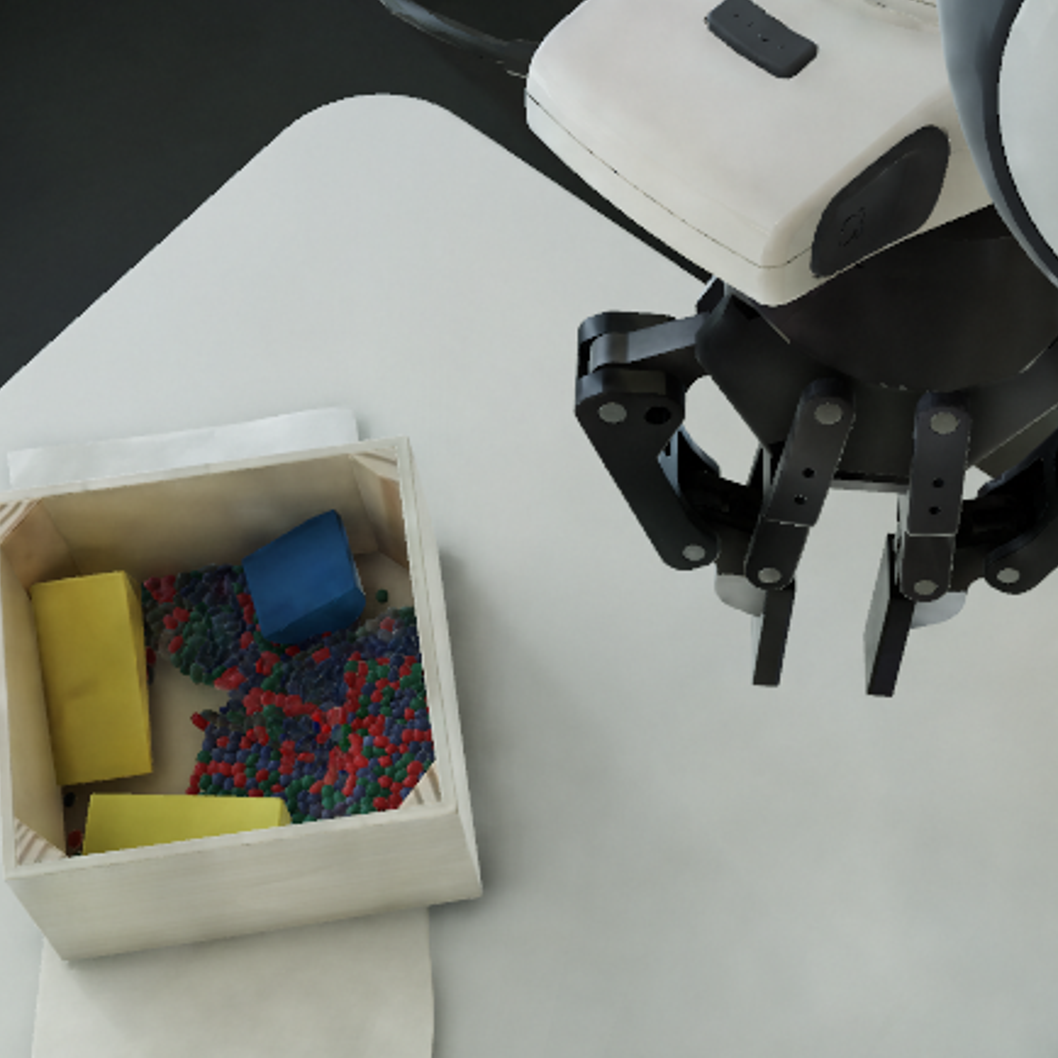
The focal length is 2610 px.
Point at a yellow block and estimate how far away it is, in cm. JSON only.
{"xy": [81, 647], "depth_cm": 81.9}
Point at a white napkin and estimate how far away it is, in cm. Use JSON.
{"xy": [323, 978], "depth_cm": 79.8}
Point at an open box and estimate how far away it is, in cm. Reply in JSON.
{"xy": [237, 698], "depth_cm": 82.8}
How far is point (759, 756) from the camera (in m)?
0.827
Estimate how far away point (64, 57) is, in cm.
126.7
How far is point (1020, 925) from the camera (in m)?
0.802
